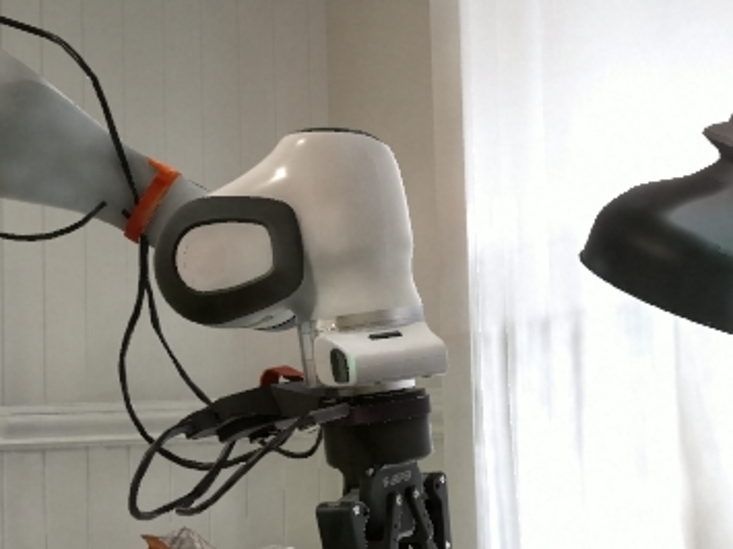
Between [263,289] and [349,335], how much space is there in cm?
6.6

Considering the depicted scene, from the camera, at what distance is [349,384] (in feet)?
2.310

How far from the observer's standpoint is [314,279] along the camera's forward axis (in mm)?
754

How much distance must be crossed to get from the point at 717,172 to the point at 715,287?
105mm

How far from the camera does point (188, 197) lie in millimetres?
892

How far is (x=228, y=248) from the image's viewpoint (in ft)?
2.461

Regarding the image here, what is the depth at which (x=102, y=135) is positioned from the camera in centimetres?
87.9

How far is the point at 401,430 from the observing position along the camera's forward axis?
749 mm

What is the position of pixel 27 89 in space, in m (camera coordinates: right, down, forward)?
(-0.250, -0.137, 0.819)

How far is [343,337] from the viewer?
734mm

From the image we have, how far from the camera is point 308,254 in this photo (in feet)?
2.472

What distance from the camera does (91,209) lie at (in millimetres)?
891

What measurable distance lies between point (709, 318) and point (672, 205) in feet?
0.291

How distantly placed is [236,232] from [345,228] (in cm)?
7.3

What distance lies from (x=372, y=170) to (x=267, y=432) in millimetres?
195

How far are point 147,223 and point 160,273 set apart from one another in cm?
13.0

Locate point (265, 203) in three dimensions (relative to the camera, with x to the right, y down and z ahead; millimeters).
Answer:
(-68, -48, 756)

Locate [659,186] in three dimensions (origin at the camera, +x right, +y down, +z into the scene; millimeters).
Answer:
(217, -65, 877)
